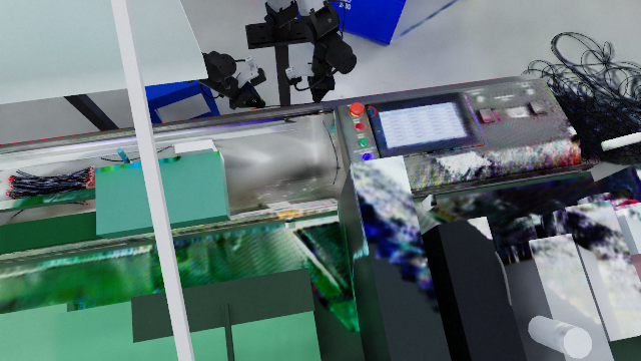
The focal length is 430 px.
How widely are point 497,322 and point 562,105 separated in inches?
67.35

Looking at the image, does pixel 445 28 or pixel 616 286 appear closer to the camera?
pixel 616 286

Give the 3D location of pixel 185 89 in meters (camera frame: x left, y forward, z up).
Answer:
(0.498, 1.605, 0.335)

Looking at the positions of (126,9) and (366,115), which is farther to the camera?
(366,115)

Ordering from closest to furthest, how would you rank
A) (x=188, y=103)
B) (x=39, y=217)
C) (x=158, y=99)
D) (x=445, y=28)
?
(x=39, y=217), (x=158, y=99), (x=188, y=103), (x=445, y=28)

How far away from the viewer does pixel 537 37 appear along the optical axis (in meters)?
2.281

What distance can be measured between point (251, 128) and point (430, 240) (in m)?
0.628

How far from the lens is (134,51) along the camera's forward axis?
1.547 ft

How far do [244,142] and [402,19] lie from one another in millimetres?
1413

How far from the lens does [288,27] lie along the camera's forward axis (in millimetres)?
1313

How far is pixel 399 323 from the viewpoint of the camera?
0.737 metres

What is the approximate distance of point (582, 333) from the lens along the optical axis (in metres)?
0.747

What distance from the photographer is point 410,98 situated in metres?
1.255

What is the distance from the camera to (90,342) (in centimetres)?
94.8

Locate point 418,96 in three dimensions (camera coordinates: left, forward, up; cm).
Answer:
(-28.5, 126.8, 24.4)

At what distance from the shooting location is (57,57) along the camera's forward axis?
0.834m

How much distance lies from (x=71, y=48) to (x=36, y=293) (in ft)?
2.014

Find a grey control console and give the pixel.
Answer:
[519, 109]
